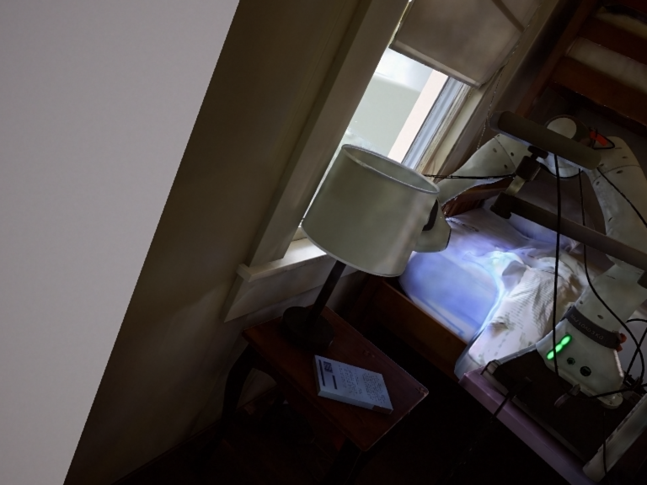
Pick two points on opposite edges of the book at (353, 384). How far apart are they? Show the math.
Actual size: about 20.0 cm
Edges: (314, 374), (388, 394)
Size in pixels = sqrt((388 - 314)^2 + (394 - 374)^2) = 77 px
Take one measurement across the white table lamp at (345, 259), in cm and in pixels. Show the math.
Actual size: about 54.3 cm
Edges: (301, 348), (395, 160)
Size in pixels = sqrt((395 - 301)^2 + (348 - 160)^2) = 210 px
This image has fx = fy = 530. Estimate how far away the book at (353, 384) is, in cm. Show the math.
Distance from the camera = focal length * actual size / size in pixels = 530 * 20.0 / 77 = 137.7 cm
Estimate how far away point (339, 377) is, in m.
1.305
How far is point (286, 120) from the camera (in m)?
1.046
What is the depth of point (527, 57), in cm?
209.1
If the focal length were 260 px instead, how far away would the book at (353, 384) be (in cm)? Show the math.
Distance from the camera = focal length * actual size / size in pixels = 260 * 20.0 / 77 = 67.5 cm
